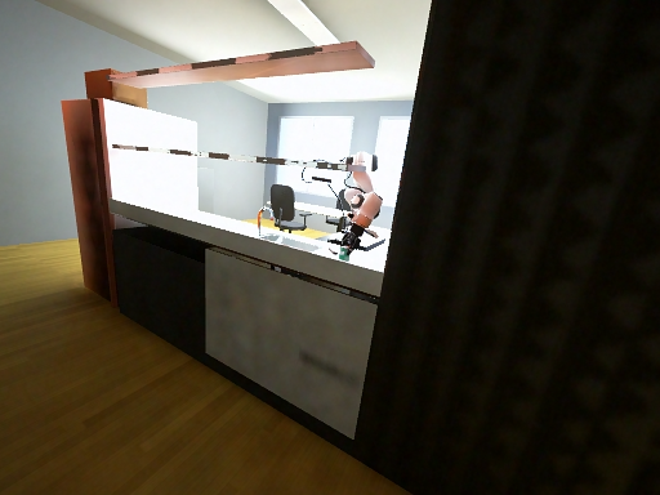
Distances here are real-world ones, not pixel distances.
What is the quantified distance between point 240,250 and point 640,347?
1.534 m

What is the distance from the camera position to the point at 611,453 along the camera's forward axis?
2.670 ft

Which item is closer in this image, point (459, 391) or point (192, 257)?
point (459, 391)

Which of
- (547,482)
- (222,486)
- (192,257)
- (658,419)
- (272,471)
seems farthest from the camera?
(192,257)

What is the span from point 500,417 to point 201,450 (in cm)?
129.8

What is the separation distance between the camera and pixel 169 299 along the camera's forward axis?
1855mm

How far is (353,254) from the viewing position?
5.442 ft

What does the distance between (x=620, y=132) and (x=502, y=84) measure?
1.053 ft

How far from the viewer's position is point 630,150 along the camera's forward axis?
0.688m

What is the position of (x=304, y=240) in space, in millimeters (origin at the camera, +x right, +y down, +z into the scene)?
(-176, -50, 1867)

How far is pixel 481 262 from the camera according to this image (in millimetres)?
895

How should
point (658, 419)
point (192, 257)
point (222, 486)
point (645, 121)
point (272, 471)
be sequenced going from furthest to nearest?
point (192, 257) → point (272, 471) → point (222, 486) → point (658, 419) → point (645, 121)

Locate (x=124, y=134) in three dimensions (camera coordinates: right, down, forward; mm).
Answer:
(-1575, -864, 2042)

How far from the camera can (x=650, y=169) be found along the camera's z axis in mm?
677

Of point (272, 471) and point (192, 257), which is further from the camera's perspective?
point (192, 257)

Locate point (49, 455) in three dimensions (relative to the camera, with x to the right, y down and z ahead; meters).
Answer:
(-1.220, 0.906, 1.160)

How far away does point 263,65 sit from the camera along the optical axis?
48.08 inches

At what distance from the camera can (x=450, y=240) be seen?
92.9cm

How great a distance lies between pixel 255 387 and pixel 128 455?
609mm

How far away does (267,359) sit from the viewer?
147.9 cm

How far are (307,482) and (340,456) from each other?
19.9cm

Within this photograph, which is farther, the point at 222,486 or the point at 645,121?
the point at 222,486

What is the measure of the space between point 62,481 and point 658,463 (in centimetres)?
207.3
